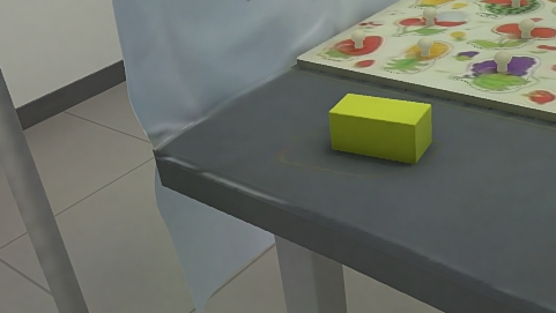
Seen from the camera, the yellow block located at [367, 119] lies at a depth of 412 millimeters.
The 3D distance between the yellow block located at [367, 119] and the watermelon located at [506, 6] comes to 272 millimeters.
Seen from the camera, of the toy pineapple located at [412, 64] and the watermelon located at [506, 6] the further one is the watermelon.
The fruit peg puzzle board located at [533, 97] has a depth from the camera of 453 millimeters.
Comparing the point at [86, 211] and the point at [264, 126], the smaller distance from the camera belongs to the point at [264, 126].
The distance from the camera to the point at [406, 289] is 344 millimeters.
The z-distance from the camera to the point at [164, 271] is 1548 millimeters.
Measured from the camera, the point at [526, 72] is 487 millimeters away.
